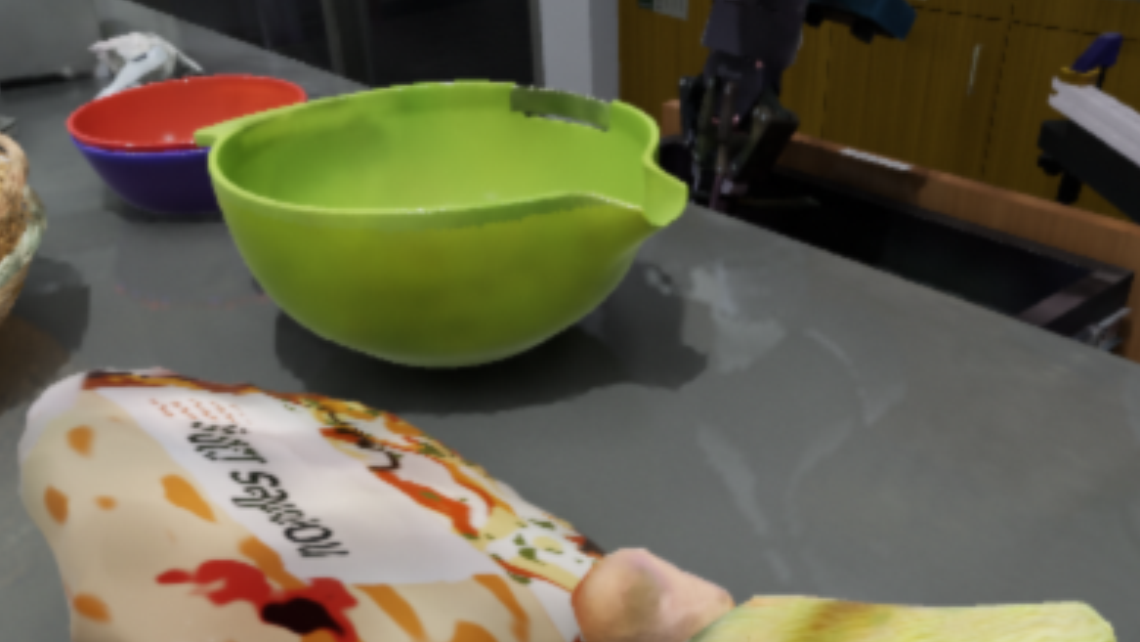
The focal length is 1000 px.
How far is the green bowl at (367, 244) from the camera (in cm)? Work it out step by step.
Actual size ≈ 17.3 cm
Edge pixels: (243, 257), (685, 183)
Apparent size = √((685 − 243)² + (257 − 183)²) = 448 px
Depth = focal length × actual size / apparent size = 1000 × 17.3 / 448 = 38.6 cm
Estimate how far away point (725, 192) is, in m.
0.764
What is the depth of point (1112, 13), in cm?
186.8
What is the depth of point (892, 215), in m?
0.798
